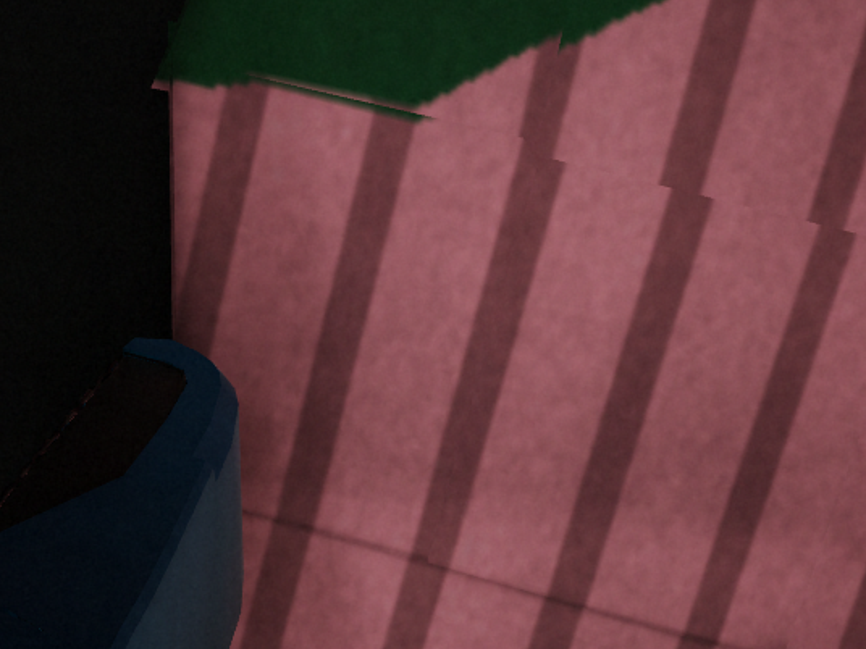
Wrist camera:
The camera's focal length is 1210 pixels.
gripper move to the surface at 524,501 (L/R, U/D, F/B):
right: 3 inches, down: 1 inch and forward: 1 inch
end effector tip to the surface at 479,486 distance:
3 inches
